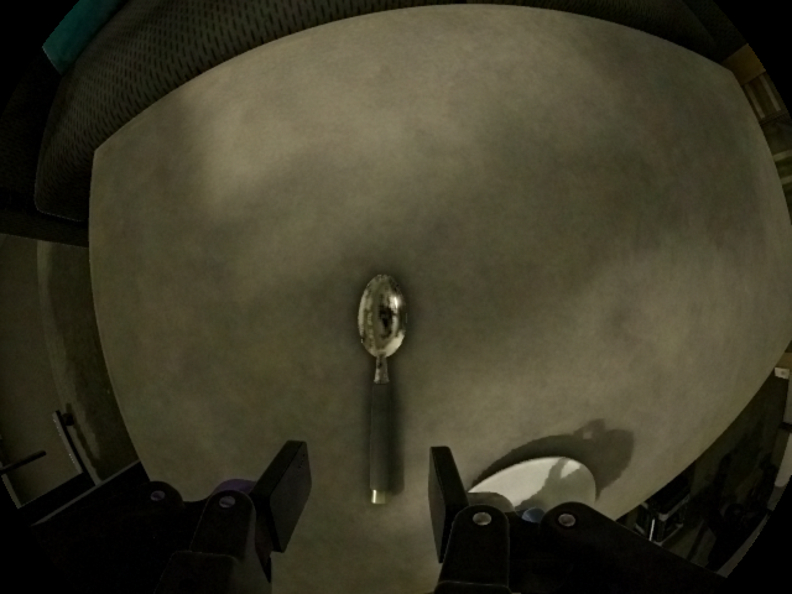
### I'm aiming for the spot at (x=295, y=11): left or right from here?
Left

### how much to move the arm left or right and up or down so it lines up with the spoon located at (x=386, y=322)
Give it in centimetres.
0.4 cm to the right, 4.5 cm up

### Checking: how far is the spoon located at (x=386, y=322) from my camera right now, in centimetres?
19.0 cm

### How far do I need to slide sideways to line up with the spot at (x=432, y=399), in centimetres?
3.4 cm to the right

